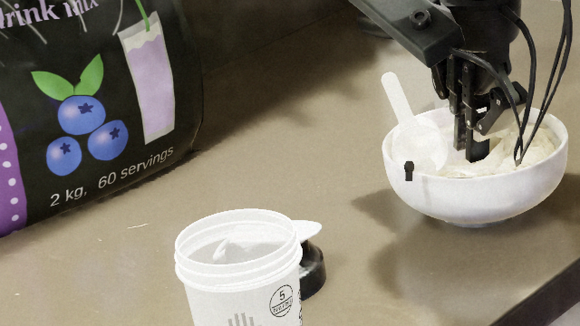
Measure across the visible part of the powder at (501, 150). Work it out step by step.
Actual size ≈ 2.4 cm
Endpoints: (492, 160), (511, 140)
Apparent size = √((511 − 492)² + (160 − 140)²) = 28 px
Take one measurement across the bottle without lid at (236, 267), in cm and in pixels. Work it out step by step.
Actual size ≈ 8.9 cm
Endpoints: (174, 267), (297, 267)
Apparent size = 297 − 174 = 123 px
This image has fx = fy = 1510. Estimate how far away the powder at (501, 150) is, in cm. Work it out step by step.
Depth = focal length × actual size ÷ apparent size = 1510 × 2.4 ÷ 28 = 129.4 cm
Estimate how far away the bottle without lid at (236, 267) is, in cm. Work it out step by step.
Depth = focal length × actual size ÷ apparent size = 1510 × 8.9 ÷ 123 = 109.3 cm
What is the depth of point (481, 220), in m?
1.297
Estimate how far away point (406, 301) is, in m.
1.233
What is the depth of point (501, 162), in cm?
133.7
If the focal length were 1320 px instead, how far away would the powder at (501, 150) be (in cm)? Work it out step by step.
Depth = focal length × actual size ÷ apparent size = 1320 × 2.4 ÷ 28 = 113.1 cm
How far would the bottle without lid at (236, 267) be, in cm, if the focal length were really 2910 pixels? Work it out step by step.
Depth = focal length × actual size ÷ apparent size = 2910 × 8.9 ÷ 123 = 210.6 cm
